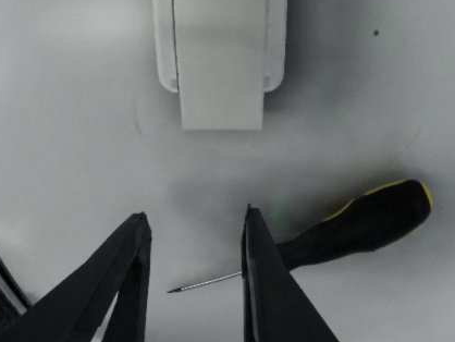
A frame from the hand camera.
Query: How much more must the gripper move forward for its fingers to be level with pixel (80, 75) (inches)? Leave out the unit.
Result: 1.2
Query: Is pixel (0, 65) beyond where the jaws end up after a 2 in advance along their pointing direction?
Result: no
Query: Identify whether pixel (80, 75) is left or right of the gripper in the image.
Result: left
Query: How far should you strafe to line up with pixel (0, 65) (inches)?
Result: left 3.6
